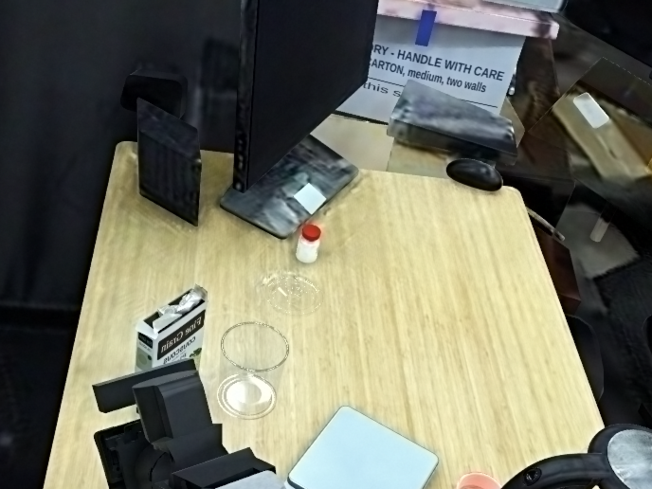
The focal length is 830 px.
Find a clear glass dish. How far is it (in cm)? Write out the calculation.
Location: (281, 293)
Edge pixels: (265, 296), (323, 296)
Size in pixels = 323 - 265 = 58 px
Actual size ≈ 8.8 cm
Depth = focal length * actual size / size in pixels = 830 * 8.8 / 58 = 125.9 cm
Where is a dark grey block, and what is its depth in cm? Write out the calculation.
Location: (491, 133)
Edge pixels: (395, 106), (514, 136)
Size in pixels = sqrt((514 - 395)^2 + (136 - 106)^2) = 123 px
Actual size ≈ 25.1 cm
Depth = focal length * actual size / size in pixels = 830 * 25.1 / 123 = 169.4 cm
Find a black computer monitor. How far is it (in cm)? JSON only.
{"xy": [284, 40], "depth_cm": 113.0}
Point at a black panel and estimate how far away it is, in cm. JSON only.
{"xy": [177, 173], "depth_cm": 130.3}
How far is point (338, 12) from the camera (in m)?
1.260
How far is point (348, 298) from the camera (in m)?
1.299
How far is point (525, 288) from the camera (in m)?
1.401
